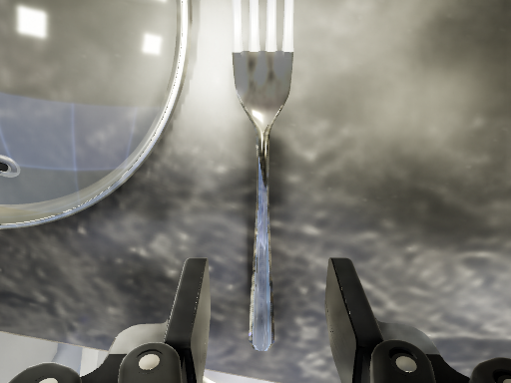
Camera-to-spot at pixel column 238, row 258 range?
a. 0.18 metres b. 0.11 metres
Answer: a
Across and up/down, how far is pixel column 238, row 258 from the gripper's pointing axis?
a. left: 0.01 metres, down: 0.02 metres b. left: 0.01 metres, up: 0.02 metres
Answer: a
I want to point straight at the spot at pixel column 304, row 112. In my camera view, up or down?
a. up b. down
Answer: a
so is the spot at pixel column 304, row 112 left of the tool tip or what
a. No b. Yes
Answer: a
